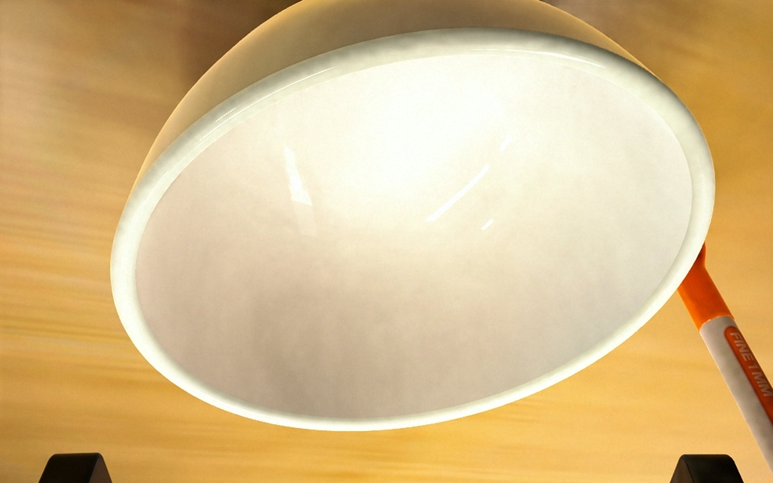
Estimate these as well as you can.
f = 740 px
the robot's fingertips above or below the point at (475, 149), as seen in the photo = Below.
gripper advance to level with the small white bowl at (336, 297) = 8.3 cm.
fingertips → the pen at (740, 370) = 12.9 cm.
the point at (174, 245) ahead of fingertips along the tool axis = 5.7 cm.
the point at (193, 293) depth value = 18.3 cm.
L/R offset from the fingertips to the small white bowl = 1.6 cm to the left.
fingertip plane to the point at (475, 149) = 10.0 cm.
